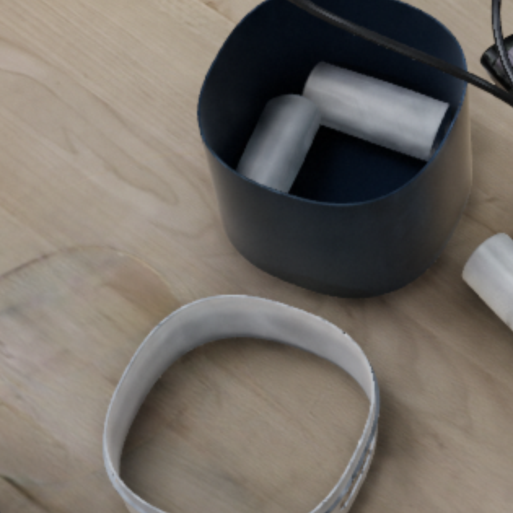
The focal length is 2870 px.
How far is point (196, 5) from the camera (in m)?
1.637
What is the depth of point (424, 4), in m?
1.633
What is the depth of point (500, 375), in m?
1.493
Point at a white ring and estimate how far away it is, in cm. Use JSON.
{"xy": [249, 313], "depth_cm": 149.1}
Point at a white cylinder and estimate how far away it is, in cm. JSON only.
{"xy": [386, 126], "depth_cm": 155.2}
